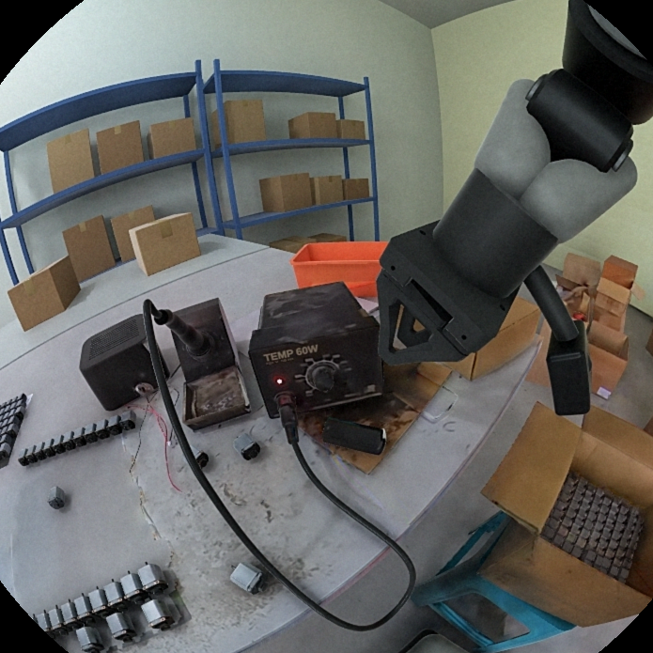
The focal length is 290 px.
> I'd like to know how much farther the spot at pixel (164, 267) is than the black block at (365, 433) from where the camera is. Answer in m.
0.644 metres
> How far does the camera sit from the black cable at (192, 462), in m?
0.131 metres
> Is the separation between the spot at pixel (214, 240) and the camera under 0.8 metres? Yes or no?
no
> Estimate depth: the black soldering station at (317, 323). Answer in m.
0.258 metres
